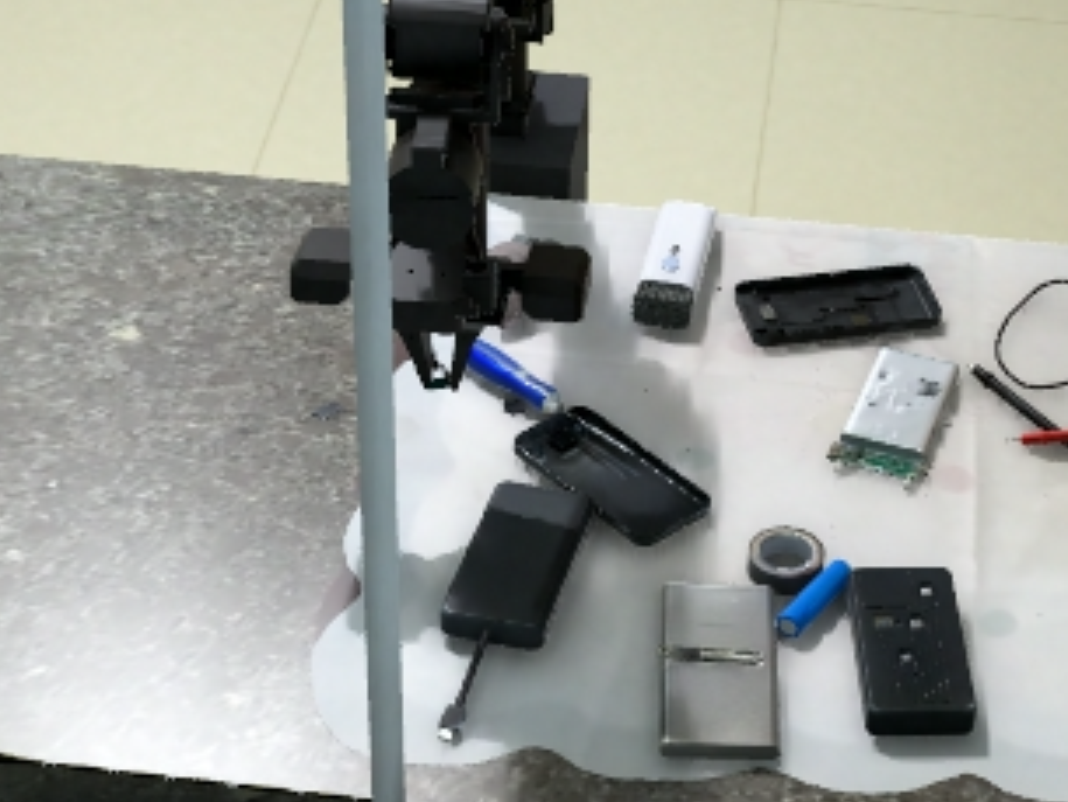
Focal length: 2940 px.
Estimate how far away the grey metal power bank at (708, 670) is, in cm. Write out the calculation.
Actual span: about 7.3 cm
Edge pixels: (661, 670), (777, 670)
Apparent span = 777 - 661 = 116 px
Distance = focal length * actual span / apparent span = 2940 * 7.3 / 116 = 185.0 cm
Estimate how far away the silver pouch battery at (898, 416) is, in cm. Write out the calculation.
Actual span: about 6.0 cm
Edge pixels: (854, 403), (934, 427)
Apparent span = sqrt((934 - 854)^2 + (427 - 403)^2) = 84 px
Distance = focal length * actual span / apparent span = 2940 * 6.0 / 84 = 210.0 cm
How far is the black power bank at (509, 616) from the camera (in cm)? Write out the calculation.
Actual span: about 7.2 cm
Edge pixels: (448, 591), (548, 632)
Apparent span = sqrt((548 - 448)^2 + (632 - 591)^2) = 108 px
Distance = focal length * actual span / apparent span = 2940 * 7.2 / 108 = 196.0 cm
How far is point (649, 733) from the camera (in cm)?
181.9
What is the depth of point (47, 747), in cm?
176.9
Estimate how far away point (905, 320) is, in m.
2.161
